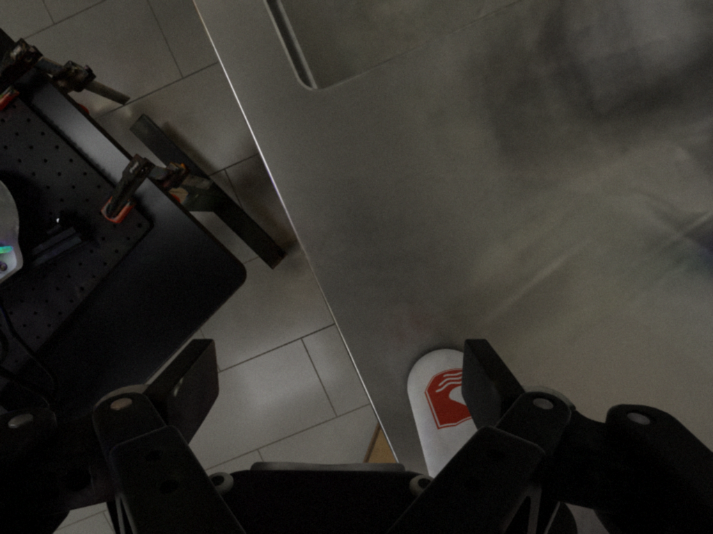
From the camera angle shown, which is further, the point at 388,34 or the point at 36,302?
the point at 388,34

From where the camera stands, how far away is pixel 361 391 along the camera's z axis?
4.537 feet

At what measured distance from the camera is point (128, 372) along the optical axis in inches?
24.25

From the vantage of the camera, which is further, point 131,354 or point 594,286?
point 131,354

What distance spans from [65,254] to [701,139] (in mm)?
810

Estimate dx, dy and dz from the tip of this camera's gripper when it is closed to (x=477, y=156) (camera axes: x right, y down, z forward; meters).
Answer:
(0.142, -0.157, 0.305)

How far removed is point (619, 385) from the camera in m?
0.485

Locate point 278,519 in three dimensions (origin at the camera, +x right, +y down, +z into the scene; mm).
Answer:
(-13, 41, 67)

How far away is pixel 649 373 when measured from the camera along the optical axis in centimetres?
48.2

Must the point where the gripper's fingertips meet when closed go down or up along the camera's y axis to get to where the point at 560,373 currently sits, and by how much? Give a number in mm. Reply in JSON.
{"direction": "down", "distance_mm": 95}

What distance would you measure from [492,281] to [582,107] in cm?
21.6

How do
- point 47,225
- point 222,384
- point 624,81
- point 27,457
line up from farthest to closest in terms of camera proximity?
point 222,384, point 47,225, point 624,81, point 27,457

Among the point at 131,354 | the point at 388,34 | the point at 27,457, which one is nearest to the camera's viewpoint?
the point at 27,457

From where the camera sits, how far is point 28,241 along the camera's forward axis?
0.581m

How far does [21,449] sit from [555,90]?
52.1cm

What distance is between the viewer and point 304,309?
53.38 inches

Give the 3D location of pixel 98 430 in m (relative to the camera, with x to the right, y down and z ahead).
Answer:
(-0.055, 0.035, 0.087)

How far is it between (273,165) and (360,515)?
43.7cm

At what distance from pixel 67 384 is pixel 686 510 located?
752mm

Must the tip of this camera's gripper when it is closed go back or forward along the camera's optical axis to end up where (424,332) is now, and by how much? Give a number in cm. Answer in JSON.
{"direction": "forward", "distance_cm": 32.7}

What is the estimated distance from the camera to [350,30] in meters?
0.682

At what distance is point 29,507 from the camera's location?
0.088 meters

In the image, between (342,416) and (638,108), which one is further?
(342,416)

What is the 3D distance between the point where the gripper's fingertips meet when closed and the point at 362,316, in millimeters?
328

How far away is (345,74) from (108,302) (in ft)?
1.706

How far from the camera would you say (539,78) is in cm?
44.9

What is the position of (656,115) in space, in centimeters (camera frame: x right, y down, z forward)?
(33.2, -16.8, 45.1)
